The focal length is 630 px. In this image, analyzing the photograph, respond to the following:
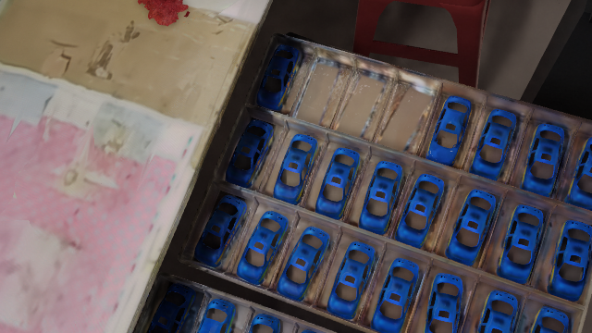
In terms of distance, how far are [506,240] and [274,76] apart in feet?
1.62

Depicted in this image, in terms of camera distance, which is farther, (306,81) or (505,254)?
(306,81)

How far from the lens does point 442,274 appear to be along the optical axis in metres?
1.02

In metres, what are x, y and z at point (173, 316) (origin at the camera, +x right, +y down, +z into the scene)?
(-0.206, 0.252, 1.051)

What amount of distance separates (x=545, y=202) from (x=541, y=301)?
0.520 feet

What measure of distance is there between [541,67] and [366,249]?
54.7cm

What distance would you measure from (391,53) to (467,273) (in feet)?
2.16

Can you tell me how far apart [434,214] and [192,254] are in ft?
1.40

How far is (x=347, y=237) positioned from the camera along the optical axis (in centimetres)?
108.3

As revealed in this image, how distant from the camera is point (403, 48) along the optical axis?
4.809 feet

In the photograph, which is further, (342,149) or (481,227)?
(342,149)

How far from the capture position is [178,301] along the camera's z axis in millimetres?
1097

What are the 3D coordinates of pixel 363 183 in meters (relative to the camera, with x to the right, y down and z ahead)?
(0.119, 0.030, 1.106)

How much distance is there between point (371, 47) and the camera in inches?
59.04

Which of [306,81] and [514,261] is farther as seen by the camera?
[306,81]

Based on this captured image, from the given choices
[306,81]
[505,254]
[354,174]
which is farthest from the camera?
[306,81]

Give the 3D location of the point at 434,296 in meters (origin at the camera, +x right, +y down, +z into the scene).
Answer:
(0.229, 0.215, 1.035)

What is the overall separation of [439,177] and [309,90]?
28.9 cm

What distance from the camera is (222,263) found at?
110.2cm

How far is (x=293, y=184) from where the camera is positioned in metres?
1.12

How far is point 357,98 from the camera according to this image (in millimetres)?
1153

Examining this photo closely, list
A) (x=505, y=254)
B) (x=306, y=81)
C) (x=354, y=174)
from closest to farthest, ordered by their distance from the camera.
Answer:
(x=505, y=254)
(x=354, y=174)
(x=306, y=81)

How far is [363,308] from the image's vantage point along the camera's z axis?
3.359 ft
